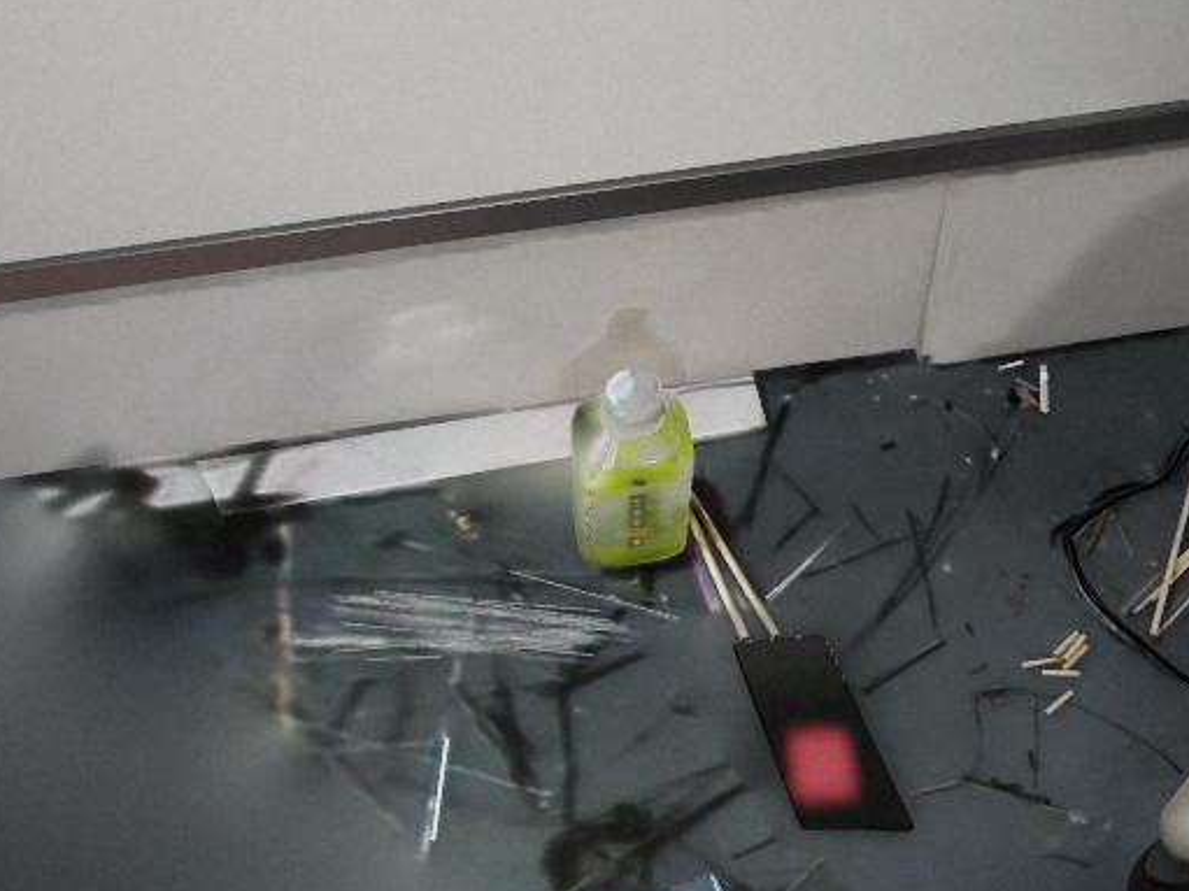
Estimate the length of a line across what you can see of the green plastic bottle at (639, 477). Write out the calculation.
Actual size ≈ 9.3 cm
Endpoints: (572, 480), (693, 476)
Apparent size = √((693 - 572)² + (480 - 476)²) = 121 px
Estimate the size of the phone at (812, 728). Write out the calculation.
Actual size ≈ 16.6 cm
Endpoints: (772, 639), (858, 830)
Apparent size = √((858 - 772)² + (830 - 639)²) = 209 px
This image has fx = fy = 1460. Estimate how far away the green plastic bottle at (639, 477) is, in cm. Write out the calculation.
Depth = focal length · actual size / apparent size = 1460 · 9.3 / 121 = 112.2 cm
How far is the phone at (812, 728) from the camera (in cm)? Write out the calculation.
Depth = focal length · actual size / apparent size = 1460 · 16.6 / 209 = 116.0 cm
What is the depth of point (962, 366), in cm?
131.5
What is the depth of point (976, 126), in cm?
109.9
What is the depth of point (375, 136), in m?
1.018
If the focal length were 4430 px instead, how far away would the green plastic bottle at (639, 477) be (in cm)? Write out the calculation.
Depth = focal length · actual size / apparent size = 4430 · 9.3 / 121 = 340.5 cm
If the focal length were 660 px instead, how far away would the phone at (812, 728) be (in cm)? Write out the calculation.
Depth = focal length · actual size / apparent size = 660 · 16.6 / 209 = 52.4 cm
